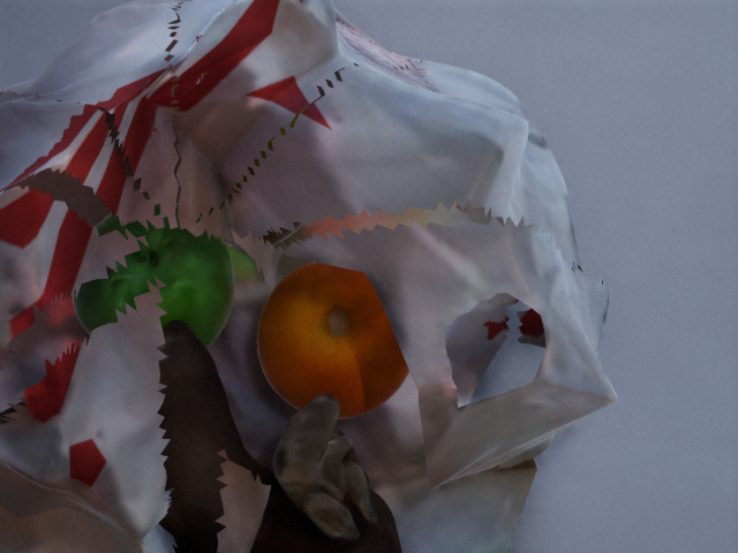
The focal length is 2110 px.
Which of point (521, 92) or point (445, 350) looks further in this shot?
point (521, 92)

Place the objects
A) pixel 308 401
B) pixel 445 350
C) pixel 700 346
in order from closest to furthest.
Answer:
pixel 445 350 → pixel 308 401 → pixel 700 346

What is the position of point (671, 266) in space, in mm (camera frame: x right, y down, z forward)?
(153, -5, 1070)

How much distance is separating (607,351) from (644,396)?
0.03 m

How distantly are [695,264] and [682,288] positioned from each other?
15 millimetres

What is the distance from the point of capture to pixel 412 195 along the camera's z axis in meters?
0.92

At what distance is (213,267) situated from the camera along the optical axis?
98.6 cm

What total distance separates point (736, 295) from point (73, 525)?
0.36 m

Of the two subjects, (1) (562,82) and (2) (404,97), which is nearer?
(2) (404,97)

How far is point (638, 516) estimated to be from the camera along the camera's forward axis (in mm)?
1023

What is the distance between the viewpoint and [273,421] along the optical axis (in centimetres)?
102.9

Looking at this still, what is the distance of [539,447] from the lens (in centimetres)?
101.0

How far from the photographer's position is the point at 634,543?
101.9cm

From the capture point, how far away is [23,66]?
1095 mm

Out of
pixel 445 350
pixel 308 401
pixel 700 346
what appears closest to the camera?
pixel 445 350

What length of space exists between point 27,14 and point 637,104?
32.2 centimetres

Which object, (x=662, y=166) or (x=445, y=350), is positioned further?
(x=662, y=166)

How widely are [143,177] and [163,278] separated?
68 mm

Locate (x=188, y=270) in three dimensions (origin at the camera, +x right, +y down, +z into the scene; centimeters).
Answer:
(-8.3, -0.3, 97.7)

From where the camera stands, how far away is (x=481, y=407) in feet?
3.02

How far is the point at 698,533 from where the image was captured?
1.02 meters

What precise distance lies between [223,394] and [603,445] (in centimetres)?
19.7

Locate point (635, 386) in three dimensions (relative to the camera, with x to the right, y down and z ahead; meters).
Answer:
(0.132, 0.055, 1.047)
